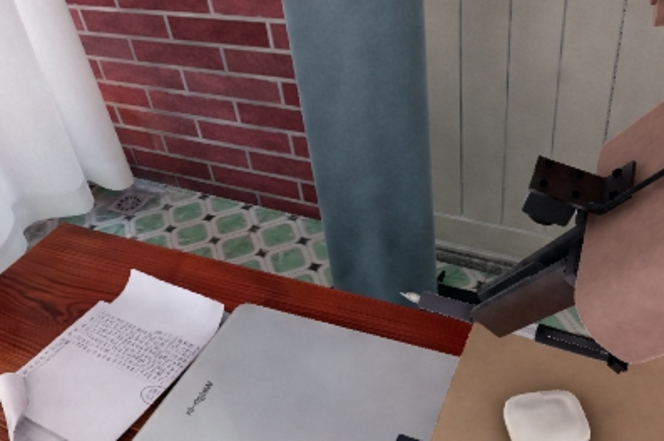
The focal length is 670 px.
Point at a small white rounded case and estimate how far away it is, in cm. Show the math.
Position in the image: (532, 431)
Opposite edges: (508, 430), (585, 417)
Span in pixels = √((585 - 508)² + (430 - 417)²) = 78 px
True span ≈ 4.9 cm
Distance = focal length × true span / span in pixels = 670 × 4.9 / 78 = 42.1 cm
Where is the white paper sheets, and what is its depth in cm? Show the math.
Position in the image: (87, 413)
Opposite edges: (49, 430), (187, 290)
Span in pixels = √((187 - 49)² + (430 - 290)²) = 197 px
True span ≈ 20.7 cm
Distance = focal length × true span / span in pixels = 670 × 20.7 / 197 = 70.4 cm
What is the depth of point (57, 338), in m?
0.764
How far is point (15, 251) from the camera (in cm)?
155.1
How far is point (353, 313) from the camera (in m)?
0.726
